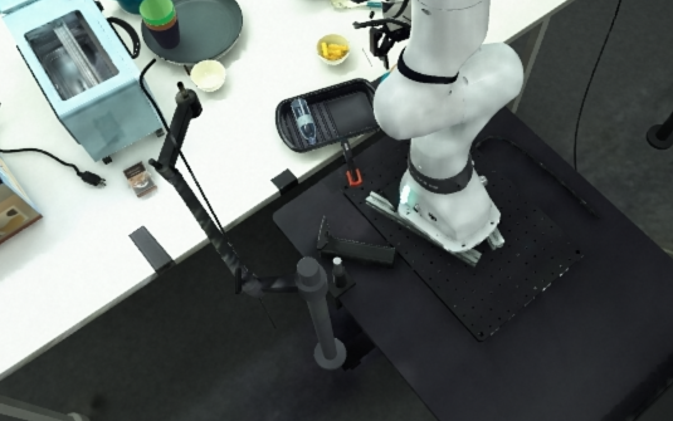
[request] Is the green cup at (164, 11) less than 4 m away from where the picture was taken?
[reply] Yes.
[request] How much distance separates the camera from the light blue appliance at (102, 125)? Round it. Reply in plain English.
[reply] Looks like 1.4 m.
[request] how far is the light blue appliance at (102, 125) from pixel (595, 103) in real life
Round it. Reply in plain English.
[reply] ~1.9 m
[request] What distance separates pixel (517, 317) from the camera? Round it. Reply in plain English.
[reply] Depth: 1.2 m.
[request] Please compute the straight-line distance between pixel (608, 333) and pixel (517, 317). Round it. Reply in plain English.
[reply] Estimated: 0.2 m.
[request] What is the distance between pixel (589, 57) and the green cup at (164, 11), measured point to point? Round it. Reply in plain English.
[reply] Just about 1.7 m.
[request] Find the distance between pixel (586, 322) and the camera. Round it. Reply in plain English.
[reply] The camera is 1.2 m from pixel (586, 322).
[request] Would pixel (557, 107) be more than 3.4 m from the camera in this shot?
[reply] No.
